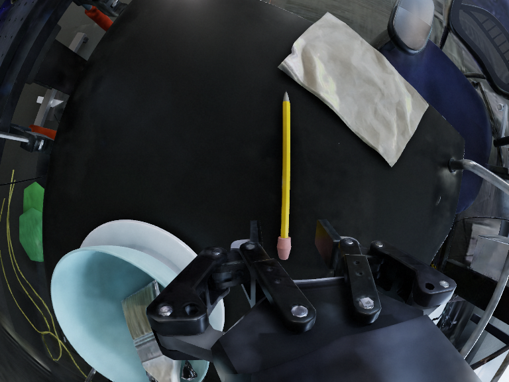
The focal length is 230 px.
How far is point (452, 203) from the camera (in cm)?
22.2
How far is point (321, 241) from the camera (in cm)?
15.4
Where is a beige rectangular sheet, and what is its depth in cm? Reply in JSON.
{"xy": [343, 62], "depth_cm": 20.5}
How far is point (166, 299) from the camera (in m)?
0.078
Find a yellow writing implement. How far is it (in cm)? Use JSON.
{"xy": [283, 244], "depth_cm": 20.7}
